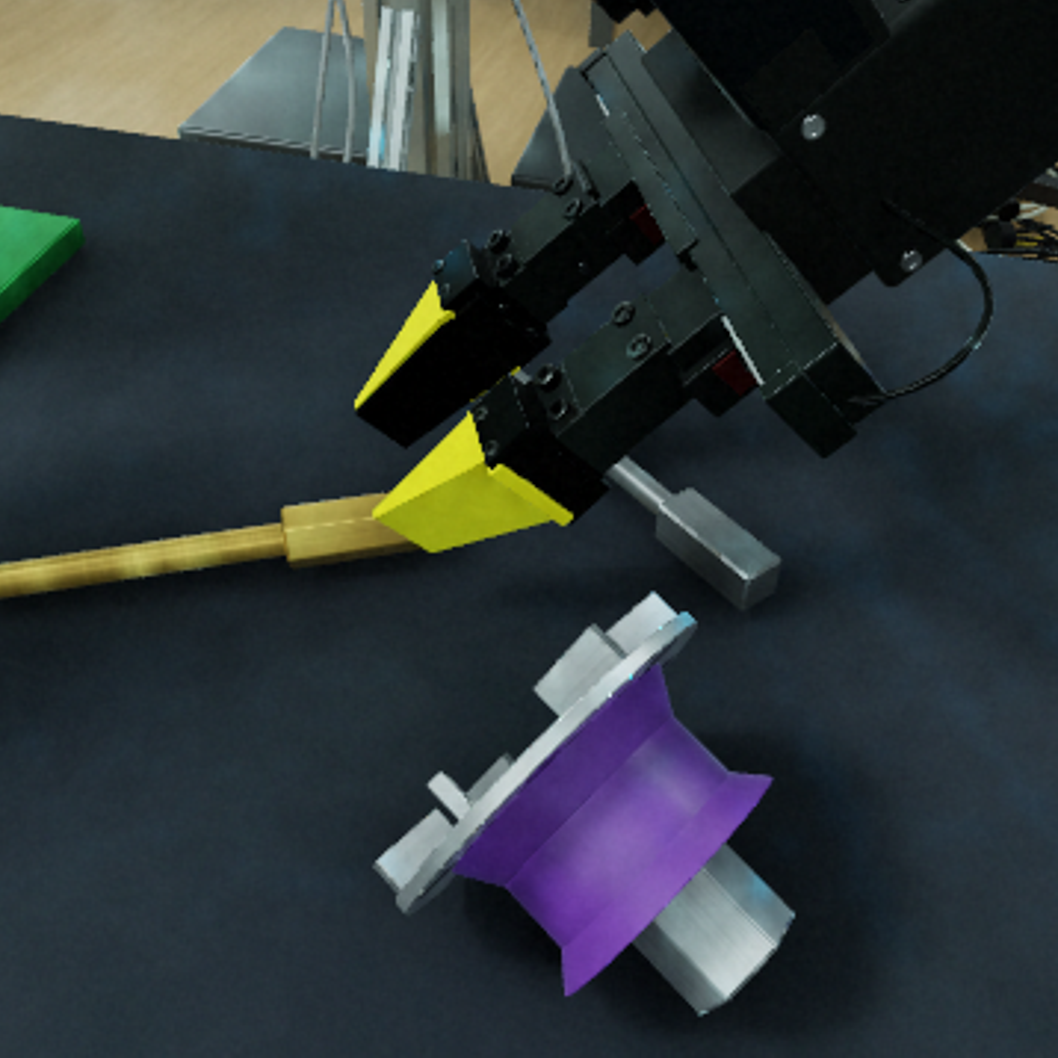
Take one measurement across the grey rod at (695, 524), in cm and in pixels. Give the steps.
Real size ≈ 1.6 cm
Edges: (672, 552), (712, 505)
Size in the image = √((712 - 672)² + (552 - 505)²) = 62 px
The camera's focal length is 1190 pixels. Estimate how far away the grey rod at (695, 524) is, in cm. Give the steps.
Distance from the camera = focal length · real size / size in the image = 1190 · 1.6 / 62 = 30.7 cm
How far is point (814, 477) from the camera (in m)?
0.333
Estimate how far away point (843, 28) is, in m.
0.201
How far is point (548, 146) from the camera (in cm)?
135.2
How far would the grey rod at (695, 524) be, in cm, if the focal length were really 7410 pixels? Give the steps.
Distance from the camera = focal length · real size / size in the image = 7410 · 1.6 / 62 = 191.2 cm
